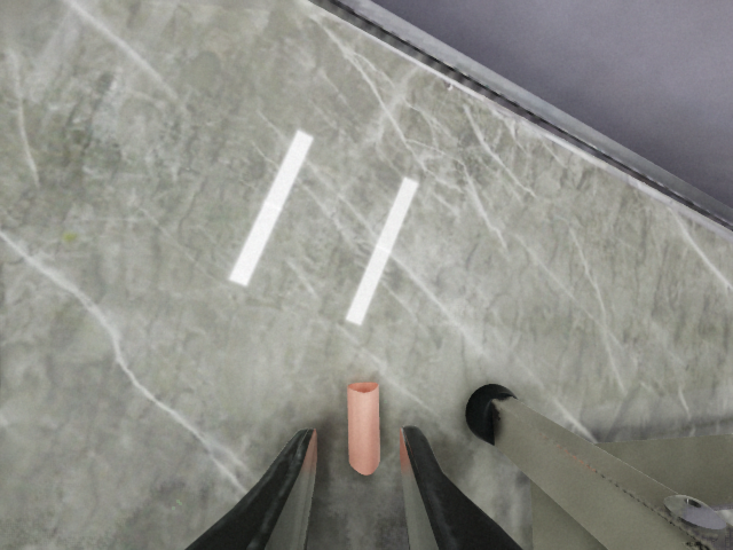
viewer distance to the point at (158, 521) (m):
0.10
the pink pen cap at (369, 430) depth (from camera) (m):
0.10
depth reading for the metal dish rack at (623, 521) (m):
0.07
Euclidean distance the metal dish rack at (623, 521) to the pink pen cap at (369, 430) (m):
0.07
direct distance the point at (693, 57)–the point at (709, 499) (m):
0.17
